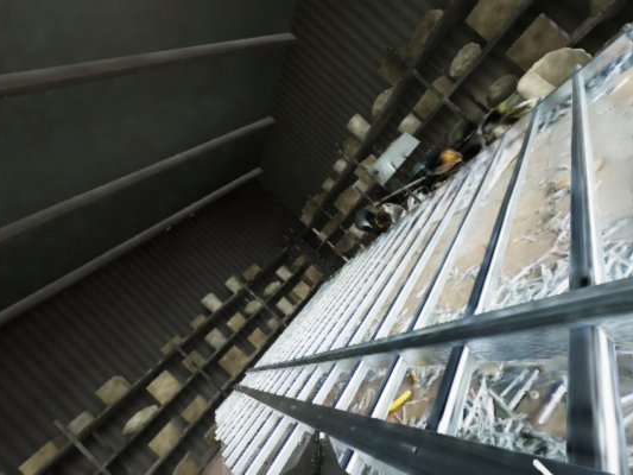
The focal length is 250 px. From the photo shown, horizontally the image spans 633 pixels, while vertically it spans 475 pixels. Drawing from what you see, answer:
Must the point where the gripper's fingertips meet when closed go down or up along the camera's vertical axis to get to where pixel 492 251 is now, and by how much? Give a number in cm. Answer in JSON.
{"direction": "up", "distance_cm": 7.8}

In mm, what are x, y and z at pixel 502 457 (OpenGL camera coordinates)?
(129, -150, -164)

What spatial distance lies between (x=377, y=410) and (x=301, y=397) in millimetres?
379

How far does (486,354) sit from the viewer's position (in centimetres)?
27.2

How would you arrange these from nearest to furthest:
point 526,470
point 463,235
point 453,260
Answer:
1. point 526,470
2. point 453,260
3. point 463,235

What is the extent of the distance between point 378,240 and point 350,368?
1240 mm

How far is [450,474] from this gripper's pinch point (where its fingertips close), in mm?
140

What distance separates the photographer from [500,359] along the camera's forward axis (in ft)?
0.861

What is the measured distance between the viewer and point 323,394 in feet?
1.842

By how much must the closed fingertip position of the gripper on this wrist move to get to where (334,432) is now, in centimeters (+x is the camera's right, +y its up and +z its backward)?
(2.6, -18.1, -23.5)

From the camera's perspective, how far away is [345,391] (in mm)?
460

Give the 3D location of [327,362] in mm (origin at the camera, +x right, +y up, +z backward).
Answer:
(33, -318, -641)

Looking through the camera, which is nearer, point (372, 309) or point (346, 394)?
point (346, 394)

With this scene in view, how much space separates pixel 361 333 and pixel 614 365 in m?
0.521

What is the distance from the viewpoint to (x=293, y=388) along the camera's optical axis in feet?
2.535

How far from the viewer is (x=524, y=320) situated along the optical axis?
0.232 m

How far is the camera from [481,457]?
0.176 meters

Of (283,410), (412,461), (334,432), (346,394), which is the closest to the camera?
(412,461)

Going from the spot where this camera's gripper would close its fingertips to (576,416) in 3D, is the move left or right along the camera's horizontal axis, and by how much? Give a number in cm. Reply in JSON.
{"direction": "right", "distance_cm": 16.4}

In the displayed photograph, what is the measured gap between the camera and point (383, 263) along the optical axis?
110.7cm

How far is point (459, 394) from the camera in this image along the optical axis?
0.255 m

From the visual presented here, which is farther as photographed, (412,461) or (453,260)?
(453,260)

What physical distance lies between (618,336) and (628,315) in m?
0.024

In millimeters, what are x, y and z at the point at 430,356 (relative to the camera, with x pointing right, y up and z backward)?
(162, -166, -342)

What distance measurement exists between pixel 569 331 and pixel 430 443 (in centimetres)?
15.2

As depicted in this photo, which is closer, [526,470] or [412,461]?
[526,470]

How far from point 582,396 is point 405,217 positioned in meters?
1.377
